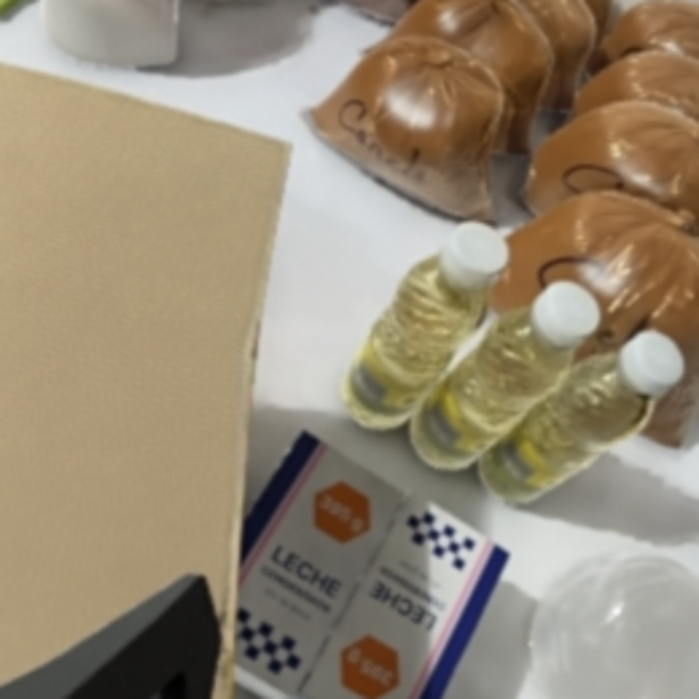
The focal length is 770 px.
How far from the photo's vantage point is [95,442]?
8.62 inches

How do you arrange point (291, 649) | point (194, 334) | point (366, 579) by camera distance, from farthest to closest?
1. point (366, 579)
2. point (291, 649)
3. point (194, 334)

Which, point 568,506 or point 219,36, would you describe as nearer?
point 568,506

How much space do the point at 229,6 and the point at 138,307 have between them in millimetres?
481

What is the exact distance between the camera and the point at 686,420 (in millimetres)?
510

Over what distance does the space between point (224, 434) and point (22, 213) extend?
100 mm

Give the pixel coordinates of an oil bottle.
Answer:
(474,383)

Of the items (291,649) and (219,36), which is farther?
(219,36)

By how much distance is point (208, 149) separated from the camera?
11.10 inches

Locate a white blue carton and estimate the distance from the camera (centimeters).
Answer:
(428, 617), 35.4 centimeters

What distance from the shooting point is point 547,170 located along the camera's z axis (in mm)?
561

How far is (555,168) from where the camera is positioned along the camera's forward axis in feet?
1.814

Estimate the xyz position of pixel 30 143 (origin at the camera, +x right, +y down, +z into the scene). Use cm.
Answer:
(-11.4, -7.3, 25.3)

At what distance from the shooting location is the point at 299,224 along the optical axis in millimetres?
540

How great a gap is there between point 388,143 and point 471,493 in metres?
0.242

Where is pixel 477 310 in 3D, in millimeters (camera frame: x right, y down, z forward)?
(61, -19, 368)

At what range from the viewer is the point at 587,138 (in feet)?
1.740

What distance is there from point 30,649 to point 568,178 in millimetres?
479

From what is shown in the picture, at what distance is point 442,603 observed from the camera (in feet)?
1.176
